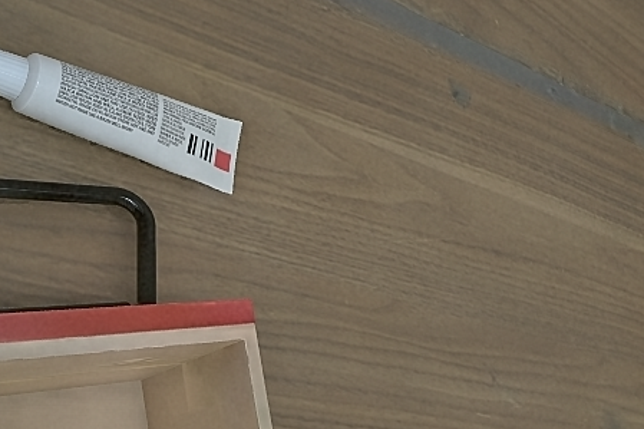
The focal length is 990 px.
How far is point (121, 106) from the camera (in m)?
0.417
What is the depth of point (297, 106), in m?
0.506
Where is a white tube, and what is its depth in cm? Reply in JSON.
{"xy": [46, 101], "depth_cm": 39.5}
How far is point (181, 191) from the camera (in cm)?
45.4
